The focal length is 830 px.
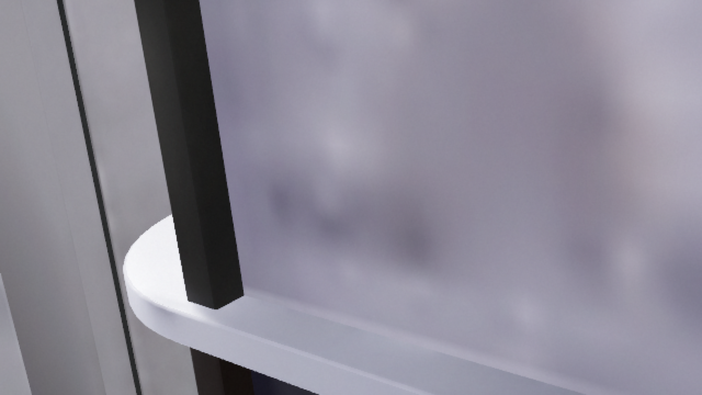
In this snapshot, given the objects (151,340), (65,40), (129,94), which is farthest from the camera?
(151,340)

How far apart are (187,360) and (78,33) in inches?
11.13

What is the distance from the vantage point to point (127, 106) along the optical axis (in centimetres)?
62.2

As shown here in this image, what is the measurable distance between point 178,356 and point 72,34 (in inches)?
10.79

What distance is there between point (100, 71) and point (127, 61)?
0.026 metres

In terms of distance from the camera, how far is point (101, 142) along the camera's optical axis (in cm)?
60.7

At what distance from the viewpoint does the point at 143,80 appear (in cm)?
63.1

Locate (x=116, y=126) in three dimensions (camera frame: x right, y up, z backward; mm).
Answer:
(-174, 53, -616)

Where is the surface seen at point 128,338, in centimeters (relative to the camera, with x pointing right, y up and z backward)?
(-17.4, -11.1, -65.2)

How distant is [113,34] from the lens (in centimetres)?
60.5

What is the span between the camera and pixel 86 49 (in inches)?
23.16

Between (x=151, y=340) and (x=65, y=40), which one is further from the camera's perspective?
(x=151, y=340)

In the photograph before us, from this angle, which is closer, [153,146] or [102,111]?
[102,111]

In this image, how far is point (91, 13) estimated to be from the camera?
58.9 cm

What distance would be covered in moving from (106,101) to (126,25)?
5.9cm

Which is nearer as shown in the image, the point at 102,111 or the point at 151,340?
the point at 102,111

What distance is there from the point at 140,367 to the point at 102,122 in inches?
7.76

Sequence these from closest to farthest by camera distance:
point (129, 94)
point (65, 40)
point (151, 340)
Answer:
1. point (65, 40)
2. point (129, 94)
3. point (151, 340)

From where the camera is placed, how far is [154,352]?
2.194 ft

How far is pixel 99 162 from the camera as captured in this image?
60.7 cm

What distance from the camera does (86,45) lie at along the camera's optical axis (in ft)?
1.929

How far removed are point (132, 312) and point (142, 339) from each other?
0.086 feet

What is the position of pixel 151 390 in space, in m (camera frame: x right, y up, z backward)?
(-0.161, -0.156, -0.671)
